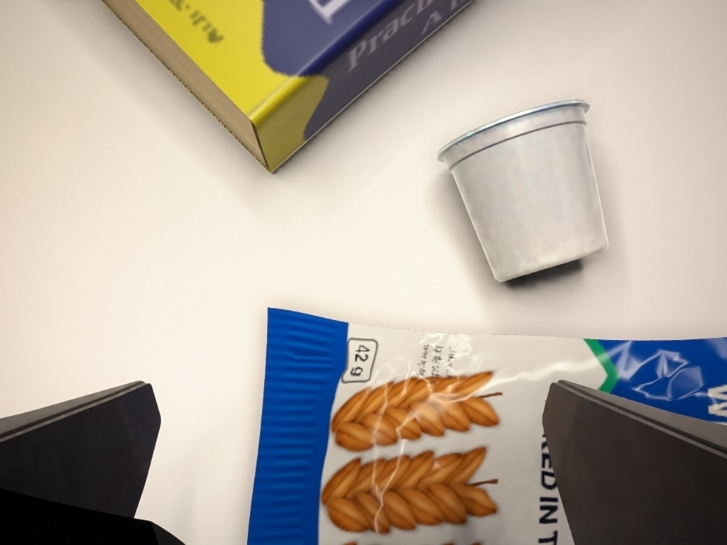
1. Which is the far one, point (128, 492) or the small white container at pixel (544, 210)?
small white container at pixel (544, 210)
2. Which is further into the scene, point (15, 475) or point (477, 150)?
point (477, 150)
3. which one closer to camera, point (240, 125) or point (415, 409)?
point (415, 409)
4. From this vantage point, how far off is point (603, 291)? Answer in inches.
9.8
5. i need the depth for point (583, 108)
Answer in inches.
8.8
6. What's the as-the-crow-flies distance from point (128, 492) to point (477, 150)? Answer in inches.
5.5
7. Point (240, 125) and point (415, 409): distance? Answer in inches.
4.3
